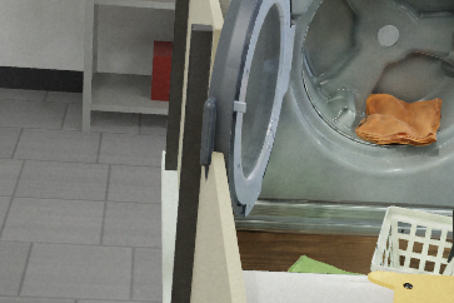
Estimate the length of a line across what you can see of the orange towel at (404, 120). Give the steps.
Physical span ≈ 8.9 cm
Opposite edges: (365, 117), (438, 123)
Span in the image = sqrt((438 - 365)^2 + (123 - 117)^2) = 73 px
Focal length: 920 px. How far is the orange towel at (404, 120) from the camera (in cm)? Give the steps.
Distance from the camera = focal length * physical span / span in the image = 920 * 8.9 / 73 = 112.2 cm
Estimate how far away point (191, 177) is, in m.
0.904
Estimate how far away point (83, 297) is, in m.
2.530
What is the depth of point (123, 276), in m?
2.651
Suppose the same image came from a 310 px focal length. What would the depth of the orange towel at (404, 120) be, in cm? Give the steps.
Distance from the camera = focal length * physical span / span in the image = 310 * 8.9 / 73 = 37.8 cm
